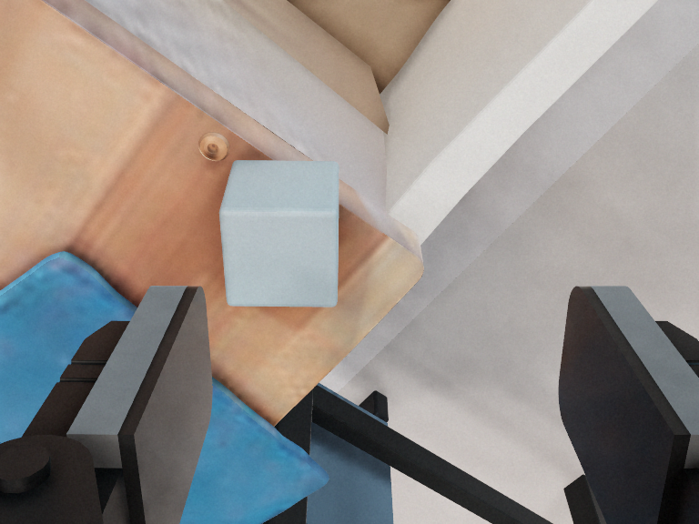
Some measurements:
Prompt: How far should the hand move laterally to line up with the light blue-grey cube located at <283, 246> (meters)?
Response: Something like 0.019 meters to the left.

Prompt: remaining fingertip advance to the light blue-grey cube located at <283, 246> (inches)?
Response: 2.1 inches ahead.

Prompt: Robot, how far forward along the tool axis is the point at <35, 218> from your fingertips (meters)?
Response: The point at <35, 218>: 0.079 meters.

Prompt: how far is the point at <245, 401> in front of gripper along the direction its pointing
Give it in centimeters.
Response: 8.8 centimeters forward.

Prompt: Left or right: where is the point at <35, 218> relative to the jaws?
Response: From what I can see, left.

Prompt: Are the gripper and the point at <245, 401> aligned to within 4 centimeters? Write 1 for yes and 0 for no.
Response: 0

